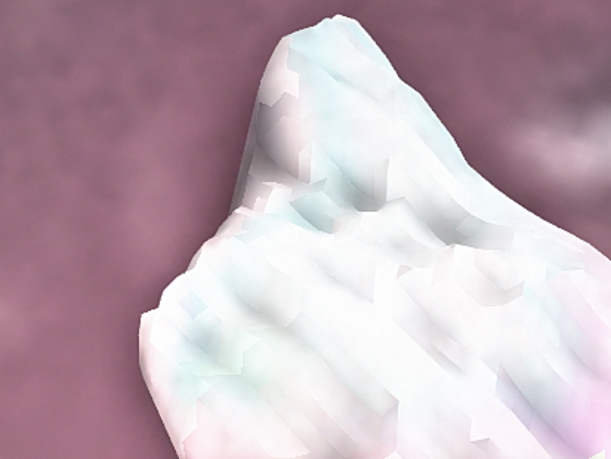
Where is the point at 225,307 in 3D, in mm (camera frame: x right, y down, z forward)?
(-13, 12, 225)

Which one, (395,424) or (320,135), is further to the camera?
(320,135)

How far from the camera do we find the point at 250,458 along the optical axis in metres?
0.217

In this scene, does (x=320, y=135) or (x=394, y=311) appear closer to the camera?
(x=394, y=311)

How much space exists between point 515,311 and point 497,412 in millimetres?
15

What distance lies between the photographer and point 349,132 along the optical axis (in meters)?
0.233

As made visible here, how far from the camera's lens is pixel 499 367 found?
21.4cm

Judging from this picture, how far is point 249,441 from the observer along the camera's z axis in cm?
21.5

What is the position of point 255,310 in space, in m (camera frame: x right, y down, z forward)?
(-0.008, 0.013, 0.225)

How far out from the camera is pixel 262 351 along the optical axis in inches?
8.46

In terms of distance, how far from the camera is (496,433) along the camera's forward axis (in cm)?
20.9

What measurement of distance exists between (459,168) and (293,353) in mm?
45

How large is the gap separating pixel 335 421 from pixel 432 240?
3.5 cm

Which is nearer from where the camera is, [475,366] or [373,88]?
[475,366]

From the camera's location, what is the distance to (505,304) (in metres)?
0.212

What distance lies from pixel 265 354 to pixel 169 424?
0.072 ft

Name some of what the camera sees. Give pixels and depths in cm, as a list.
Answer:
- white irregular chunk [416,385]: 21.2 cm

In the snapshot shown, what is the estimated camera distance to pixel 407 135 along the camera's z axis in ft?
0.756
